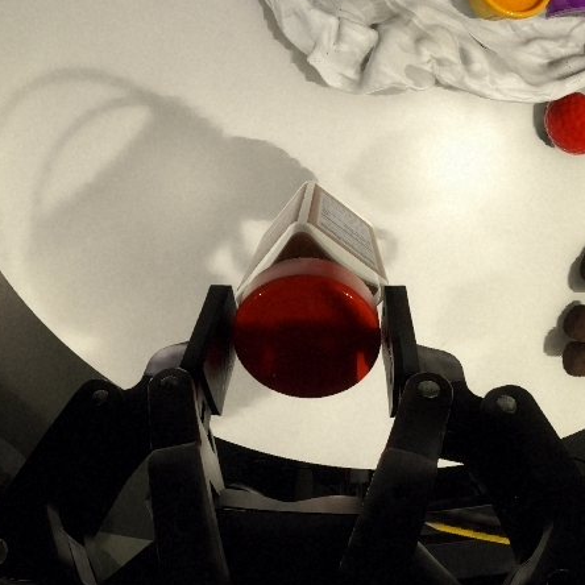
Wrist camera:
### 300 millimetres: is the point at (278, 366) farther than that from the camera?
a. Yes b. No
b.

### i need the depth for the red rounded toy @ (571, 124)
a. 109 millimetres b. 229 millimetres
b.

### Is the point at (53, 397) more in the foreground than the point at (364, 540)?
a. No b. Yes
a.

### Which is the more distant of the point at (65, 369) and the point at (336, 561)?
a. the point at (65, 369) b. the point at (336, 561)
a.

### How far is the point at (488, 69) from where the picture was taken?
a. 386 millimetres b. 218 millimetres c. 682 millimetres
b.

### How far apart, point to point, are the point at (364, 540) and the point at (488, 69)?
a. 792 millimetres b. 450 millimetres c. 255 millimetres
c.

### So is the point at (511, 45) further from the camera than 100 millimetres, would you say?
a. Yes b. No
a.

